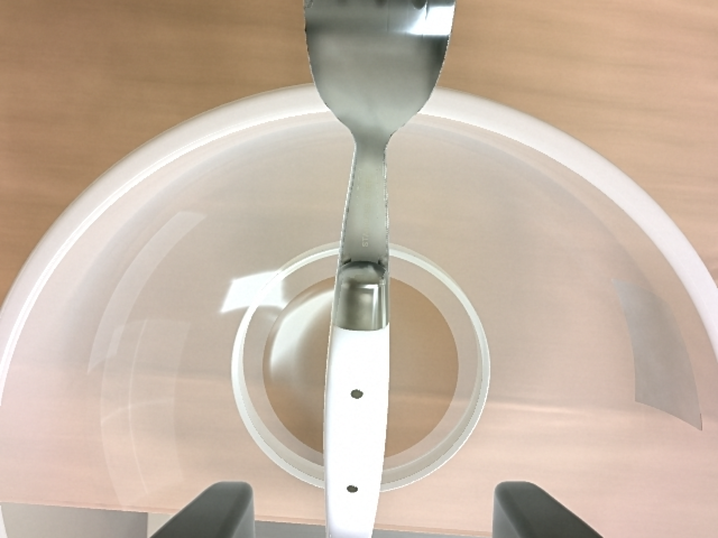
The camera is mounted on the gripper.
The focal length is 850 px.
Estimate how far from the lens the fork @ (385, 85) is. The depth is 15.0 centimetres.
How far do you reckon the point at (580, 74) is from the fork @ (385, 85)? The distance is about 10.9 centimetres.
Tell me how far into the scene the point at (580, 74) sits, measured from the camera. 24.0 centimetres.
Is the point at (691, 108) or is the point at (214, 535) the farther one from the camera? The point at (691, 108) is further.
